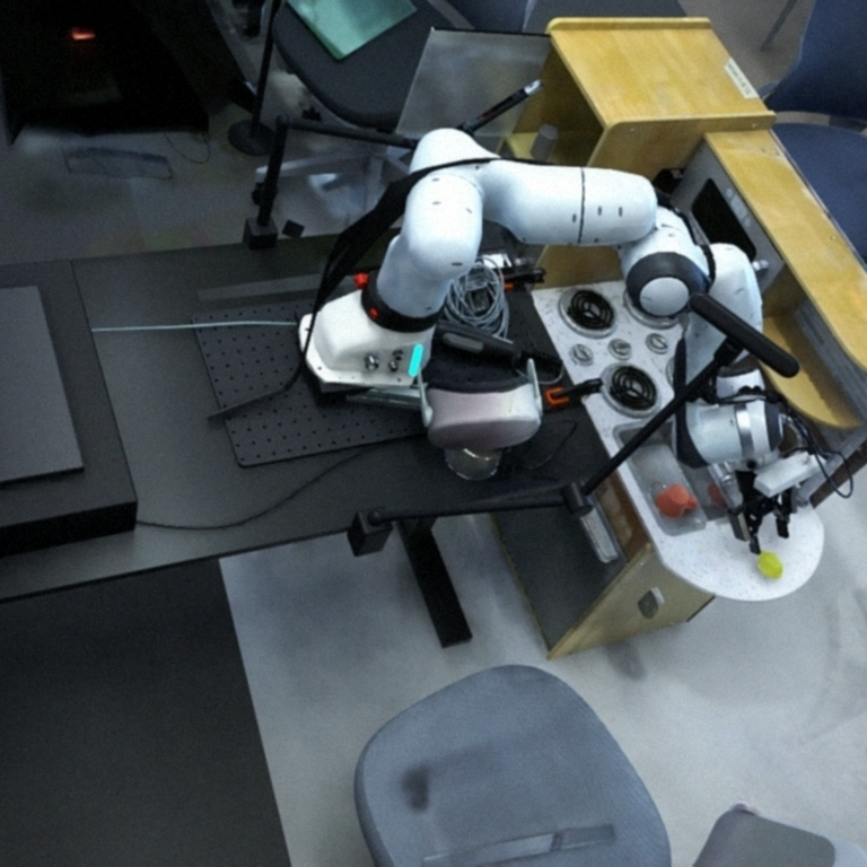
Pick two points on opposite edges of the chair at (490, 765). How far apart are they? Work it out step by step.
Physical size ≈ 47.8 cm
Endpoints: (356, 765), (633, 765)
Apparent size = 633 − 356 = 277 px
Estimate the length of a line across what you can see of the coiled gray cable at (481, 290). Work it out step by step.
Physical size ≈ 13.1 cm
Endpoints: (471, 326), (491, 259)
Apparent size = √((491 − 471)² + (326 − 259)²) = 70 px
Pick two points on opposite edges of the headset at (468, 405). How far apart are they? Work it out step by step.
Physical size ≈ 19.2 cm
Endpoints: (421, 408), (540, 402)
Apparent size = √((540 − 421)² + (408 − 402)²) = 119 px
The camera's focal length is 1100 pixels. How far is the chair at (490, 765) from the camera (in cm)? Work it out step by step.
Distance from the camera = focal length × physical size / apparent size = 1100 × 47.8 / 277 = 189.8 cm
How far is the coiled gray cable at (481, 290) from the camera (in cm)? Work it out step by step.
Distance from the camera = focal length × physical size / apparent size = 1100 × 13.1 / 70 = 205.9 cm
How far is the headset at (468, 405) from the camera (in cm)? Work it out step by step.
Distance from the camera = focal length × physical size / apparent size = 1100 × 19.2 / 119 = 177.5 cm
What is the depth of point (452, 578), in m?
2.51
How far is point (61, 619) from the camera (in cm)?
220.1
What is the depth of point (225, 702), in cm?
220.2
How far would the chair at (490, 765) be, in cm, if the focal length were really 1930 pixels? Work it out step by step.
Distance from the camera = focal length × physical size / apparent size = 1930 × 47.8 / 277 = 333.0 cm
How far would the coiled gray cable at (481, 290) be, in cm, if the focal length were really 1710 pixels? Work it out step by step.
Distance from the camera = focal length × physical size / apparent size = 1710 × 13.1 / 70 = 320.0 cm
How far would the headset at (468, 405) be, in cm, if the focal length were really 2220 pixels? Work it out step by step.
Distance from the camera = focal length × physical size / apparent size = 2220 × 19.2 / 119 = 358.2 cm
